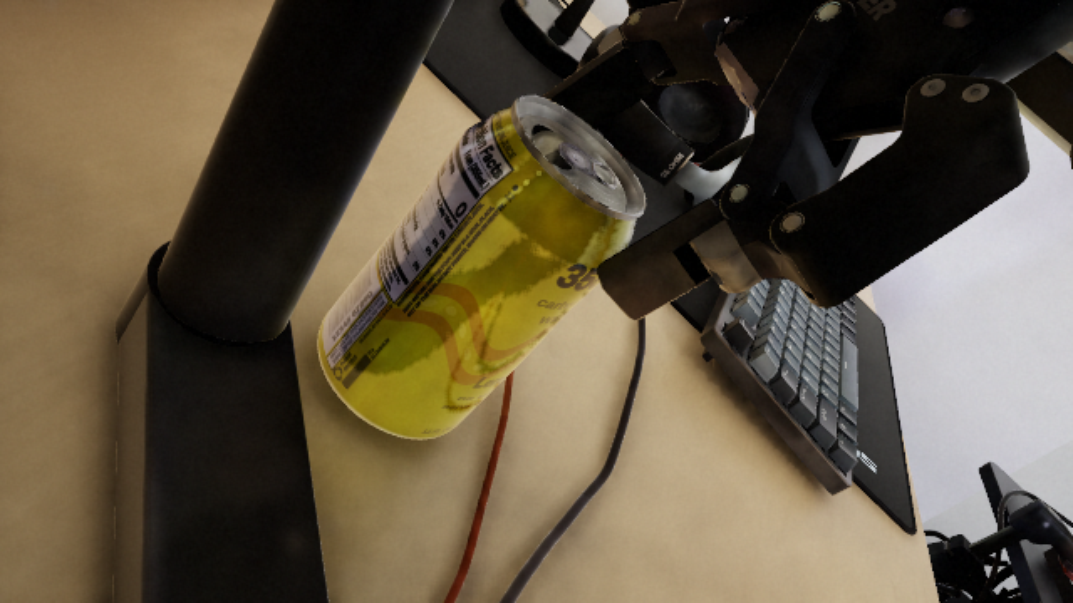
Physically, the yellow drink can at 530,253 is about 0.13 m in length.
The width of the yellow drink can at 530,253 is 0.06 m.
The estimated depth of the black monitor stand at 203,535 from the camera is 0.19 m.
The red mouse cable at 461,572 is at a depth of 0.26 m.
